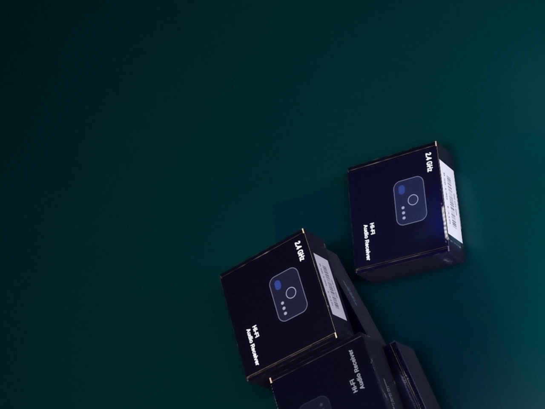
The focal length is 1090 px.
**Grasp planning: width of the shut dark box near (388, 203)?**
99 millimeters

